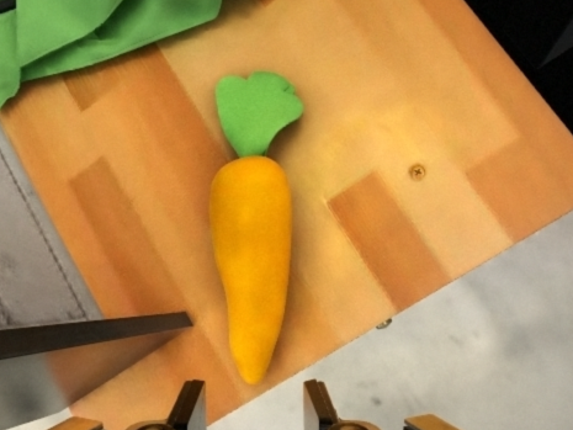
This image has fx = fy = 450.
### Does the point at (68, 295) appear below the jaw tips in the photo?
no

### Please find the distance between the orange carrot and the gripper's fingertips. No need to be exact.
~3 inches

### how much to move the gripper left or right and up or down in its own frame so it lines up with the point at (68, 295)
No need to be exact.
left by 4 inches, up by 1 inch

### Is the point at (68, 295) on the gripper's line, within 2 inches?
no

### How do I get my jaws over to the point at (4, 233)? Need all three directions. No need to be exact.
left by 5 inches, up by 2 inches, forward by 3 inches

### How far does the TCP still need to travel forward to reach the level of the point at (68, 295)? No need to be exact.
~3 inches

